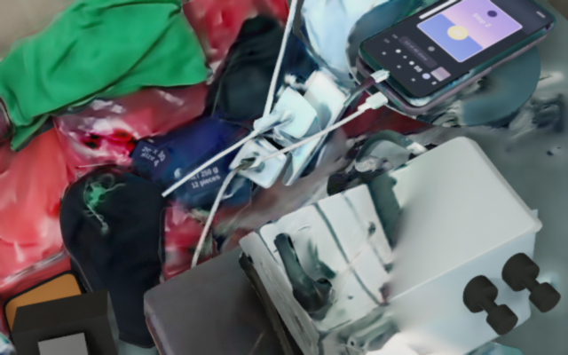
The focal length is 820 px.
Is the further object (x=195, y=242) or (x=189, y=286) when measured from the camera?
(x=195, y=242)

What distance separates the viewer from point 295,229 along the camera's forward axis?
509 millimetres

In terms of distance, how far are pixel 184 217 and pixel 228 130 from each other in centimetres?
9.4

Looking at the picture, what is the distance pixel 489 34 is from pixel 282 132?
195mm

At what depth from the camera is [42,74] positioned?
0.688 m

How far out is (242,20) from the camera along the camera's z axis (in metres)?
0.743

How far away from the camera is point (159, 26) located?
68.0 centimetres

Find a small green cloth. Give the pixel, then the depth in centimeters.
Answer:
(31, 83), 69.9 centimeters

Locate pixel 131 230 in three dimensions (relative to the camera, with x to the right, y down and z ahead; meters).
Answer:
(-0.126, 0.044, 0.677)

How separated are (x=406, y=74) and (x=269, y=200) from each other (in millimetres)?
170

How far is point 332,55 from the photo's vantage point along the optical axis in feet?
2.562

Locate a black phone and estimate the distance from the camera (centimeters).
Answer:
(439, 41), 68.5 centimeters

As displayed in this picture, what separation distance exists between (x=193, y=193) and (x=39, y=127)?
5.93 inches

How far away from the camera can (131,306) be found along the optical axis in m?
0.676

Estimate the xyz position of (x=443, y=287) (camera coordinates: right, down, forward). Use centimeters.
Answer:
(9.7, 6.7, 49.5)

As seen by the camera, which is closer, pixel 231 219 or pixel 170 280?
pixel 170 280

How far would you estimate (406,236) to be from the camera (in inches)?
19.85

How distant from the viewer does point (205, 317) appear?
1.975 feet

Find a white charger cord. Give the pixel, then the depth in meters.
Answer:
[250, 162], 0.703 meters

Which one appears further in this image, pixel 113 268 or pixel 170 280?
pixel 113 268
